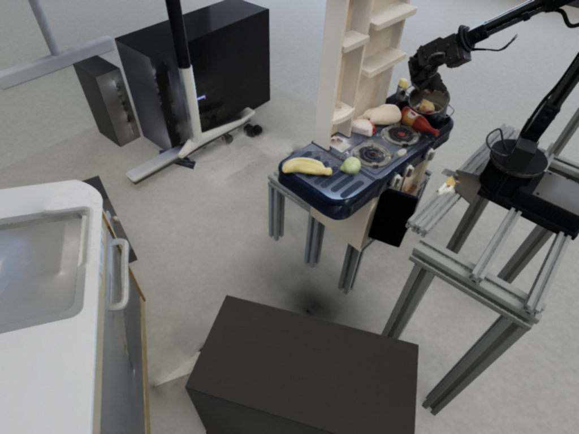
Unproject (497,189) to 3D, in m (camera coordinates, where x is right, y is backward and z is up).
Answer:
(0.402, -0.740, 0.053)

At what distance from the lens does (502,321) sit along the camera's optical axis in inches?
25.71

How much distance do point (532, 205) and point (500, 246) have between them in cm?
11.7

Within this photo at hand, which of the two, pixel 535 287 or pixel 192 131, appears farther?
pixel 192 131

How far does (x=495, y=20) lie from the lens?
605 mm

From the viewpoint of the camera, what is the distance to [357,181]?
2.587 ft

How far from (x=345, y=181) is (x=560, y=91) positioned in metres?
0.385

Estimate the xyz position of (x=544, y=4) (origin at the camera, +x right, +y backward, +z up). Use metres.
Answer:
(0.375, -0.563, 0.312)

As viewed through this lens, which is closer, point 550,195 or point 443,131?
point 550,195

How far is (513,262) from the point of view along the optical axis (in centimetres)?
108.9

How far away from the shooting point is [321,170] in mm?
776

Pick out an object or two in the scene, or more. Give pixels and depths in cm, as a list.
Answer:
- red ketchup bottle (407, 120): 90.4 cm
- yellow banana (319, 169): 77.5 cm
- cream coloured bottle (385, 116): 89.3 cm
- light green fruit (354, 164): 77.8 cm

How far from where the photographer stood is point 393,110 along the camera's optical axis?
891mm

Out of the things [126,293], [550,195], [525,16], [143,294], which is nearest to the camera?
[525,16]

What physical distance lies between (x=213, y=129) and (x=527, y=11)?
1.284 meters

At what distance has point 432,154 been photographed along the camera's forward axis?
0.874 meters

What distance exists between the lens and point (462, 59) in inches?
25.59

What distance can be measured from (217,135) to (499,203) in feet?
3.885
